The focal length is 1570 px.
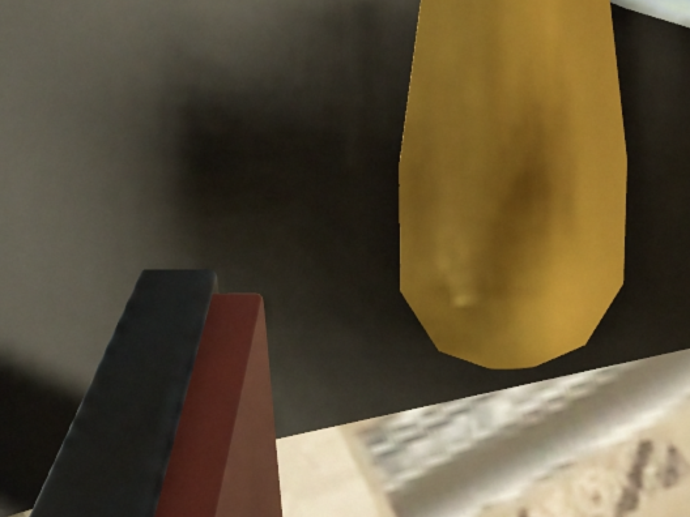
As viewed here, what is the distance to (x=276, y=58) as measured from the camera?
168mm

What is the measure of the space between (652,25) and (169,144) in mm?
54

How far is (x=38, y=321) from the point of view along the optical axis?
0.601 feet

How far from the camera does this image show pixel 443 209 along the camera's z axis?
13.6cm

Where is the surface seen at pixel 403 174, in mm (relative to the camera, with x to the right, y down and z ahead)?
(5, -7, 136)

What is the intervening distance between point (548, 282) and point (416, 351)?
0.04m

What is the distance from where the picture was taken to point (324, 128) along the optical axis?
17.0cm

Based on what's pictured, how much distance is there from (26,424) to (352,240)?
4.6 cm

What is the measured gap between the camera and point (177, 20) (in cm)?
16.7

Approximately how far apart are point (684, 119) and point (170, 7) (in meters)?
0.06

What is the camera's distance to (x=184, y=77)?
0.17 m

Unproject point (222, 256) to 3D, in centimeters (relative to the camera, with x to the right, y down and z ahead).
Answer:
(-1.4, 0.0, 17.8)

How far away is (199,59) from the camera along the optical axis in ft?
0.55

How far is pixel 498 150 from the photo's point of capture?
0.13 meters

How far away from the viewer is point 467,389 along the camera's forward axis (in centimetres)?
18.3

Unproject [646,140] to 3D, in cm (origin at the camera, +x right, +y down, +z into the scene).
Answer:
(3.3, -1.3, 16.8)
